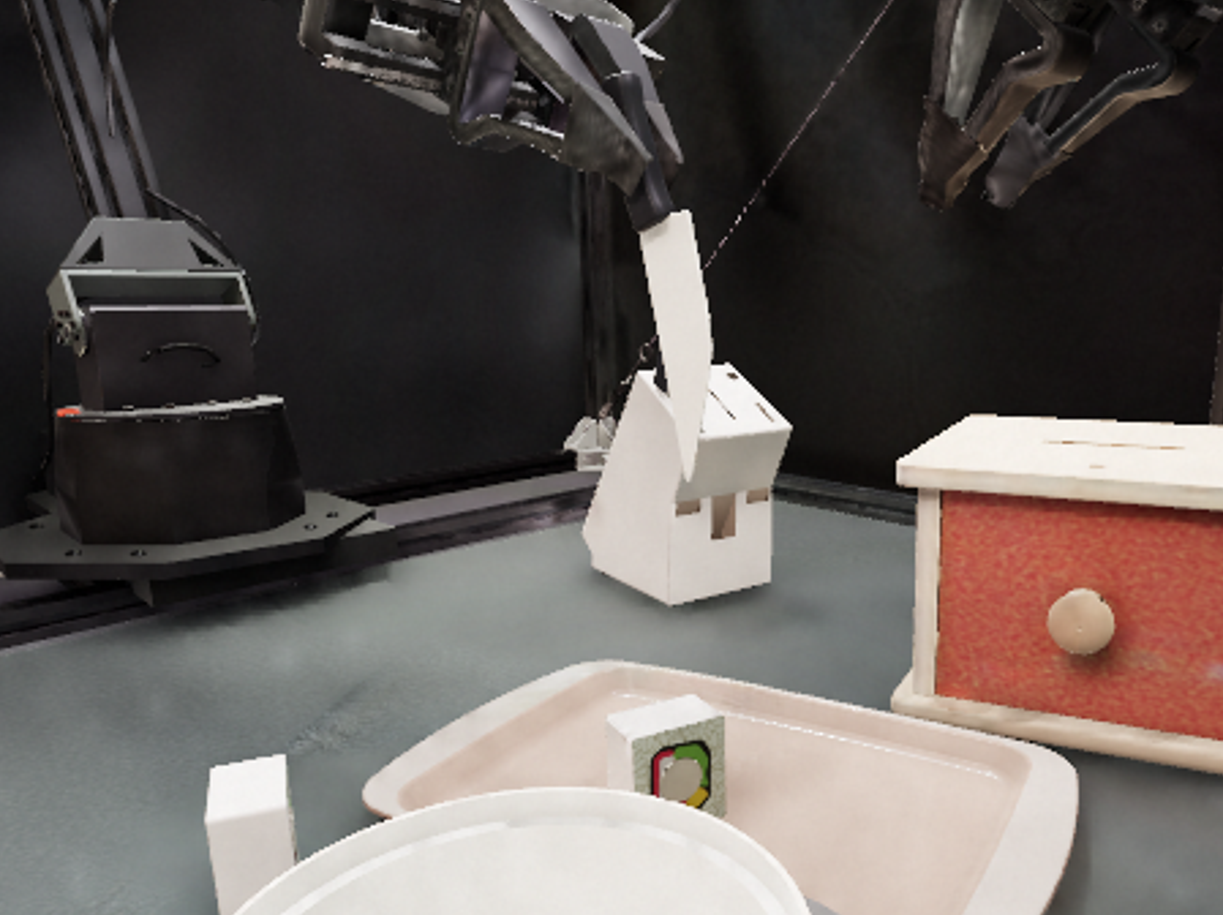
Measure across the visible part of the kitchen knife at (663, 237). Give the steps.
True span ~ 12.0 cm
Endpoints: (627, 70), (702, 414)
Span in pixels = sqrt((702 - 627)**2 + (414 - 70)**2) = 352 px
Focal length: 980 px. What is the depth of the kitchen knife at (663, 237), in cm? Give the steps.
Depth = focal length * true span / span in pixels = 980 * 12.0 / 352 = 33.4 cm
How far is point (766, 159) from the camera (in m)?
0.80
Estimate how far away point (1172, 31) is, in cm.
33.4
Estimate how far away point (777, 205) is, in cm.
80.5
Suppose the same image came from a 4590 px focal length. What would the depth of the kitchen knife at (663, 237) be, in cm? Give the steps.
Depth = focal length * true span / span in pixels = 4590 * 12.0 / 352 = 156.5 cm
